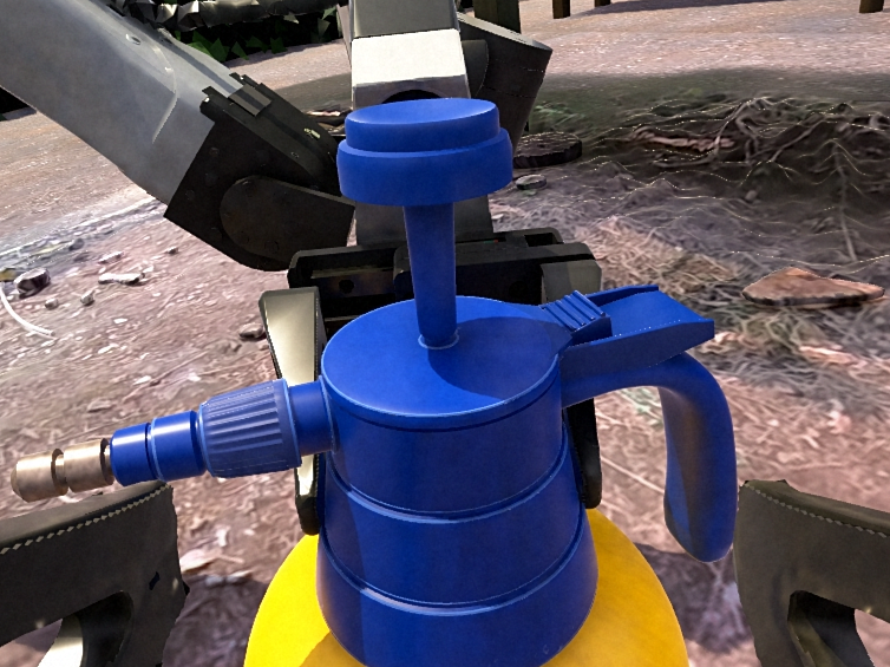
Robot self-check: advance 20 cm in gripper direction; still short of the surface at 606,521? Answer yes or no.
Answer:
No.
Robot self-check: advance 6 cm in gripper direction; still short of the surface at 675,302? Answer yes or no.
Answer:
Yes.
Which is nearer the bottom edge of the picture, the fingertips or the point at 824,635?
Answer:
The point at 824,635.
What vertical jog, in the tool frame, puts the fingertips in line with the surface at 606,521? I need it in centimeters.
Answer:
Down: 7.0 cm.
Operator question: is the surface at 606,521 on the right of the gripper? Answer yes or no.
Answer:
Yes.
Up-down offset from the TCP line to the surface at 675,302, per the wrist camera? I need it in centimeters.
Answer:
Up: 0.8 cm.
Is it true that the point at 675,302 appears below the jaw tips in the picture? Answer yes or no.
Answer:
No.
